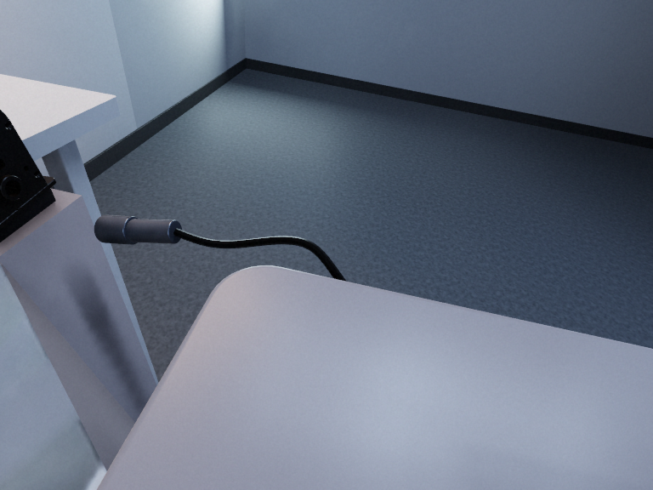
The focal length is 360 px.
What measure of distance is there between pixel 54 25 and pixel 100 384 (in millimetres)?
1510

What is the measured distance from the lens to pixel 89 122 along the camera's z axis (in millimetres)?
444

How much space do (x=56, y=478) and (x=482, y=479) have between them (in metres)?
0.236

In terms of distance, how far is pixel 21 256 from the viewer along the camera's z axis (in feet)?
0.874

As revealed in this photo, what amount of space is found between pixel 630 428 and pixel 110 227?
1.079ft

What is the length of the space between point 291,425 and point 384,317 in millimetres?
72

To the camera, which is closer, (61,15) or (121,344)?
(121,344)

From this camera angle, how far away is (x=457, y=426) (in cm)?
14.8

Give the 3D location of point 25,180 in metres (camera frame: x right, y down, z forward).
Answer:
(-0.227, -0.049, 0.271)

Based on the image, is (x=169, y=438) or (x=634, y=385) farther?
(x=634, y=385)

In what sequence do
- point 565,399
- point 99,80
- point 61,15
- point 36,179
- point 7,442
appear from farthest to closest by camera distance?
point 99,80 → point 61,15 → point 36,179 → point 7,442 → point 565,399

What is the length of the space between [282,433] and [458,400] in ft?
0.253

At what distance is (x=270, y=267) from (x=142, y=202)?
4.914 feet

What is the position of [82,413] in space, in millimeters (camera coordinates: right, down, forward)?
(-157, 108, 230)

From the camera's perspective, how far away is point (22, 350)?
0.234 metres

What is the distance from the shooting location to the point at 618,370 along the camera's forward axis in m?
0.180

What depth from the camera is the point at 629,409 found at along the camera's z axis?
0.537ft

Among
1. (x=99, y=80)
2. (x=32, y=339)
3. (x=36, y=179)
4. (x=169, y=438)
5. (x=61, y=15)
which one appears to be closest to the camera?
(x=169, y=438)

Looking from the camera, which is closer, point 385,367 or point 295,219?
point 385,367

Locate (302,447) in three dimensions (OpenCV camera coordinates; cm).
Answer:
(-0.9, 7.6, 13.4)

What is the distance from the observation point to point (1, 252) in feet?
0.846

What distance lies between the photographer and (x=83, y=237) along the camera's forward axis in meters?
0.310

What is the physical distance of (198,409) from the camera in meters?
0.140
